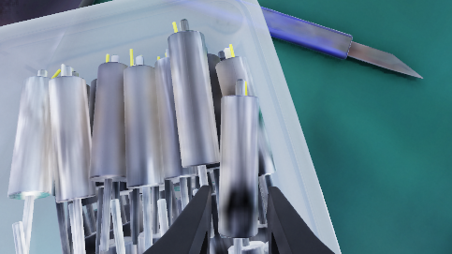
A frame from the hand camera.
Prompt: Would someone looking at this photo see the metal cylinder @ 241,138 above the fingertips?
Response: Yes

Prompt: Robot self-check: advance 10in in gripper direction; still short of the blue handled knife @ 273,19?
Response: No

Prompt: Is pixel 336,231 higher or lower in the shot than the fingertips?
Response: Lower

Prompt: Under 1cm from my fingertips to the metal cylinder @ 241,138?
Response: No

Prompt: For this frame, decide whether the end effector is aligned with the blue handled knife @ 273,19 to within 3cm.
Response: No

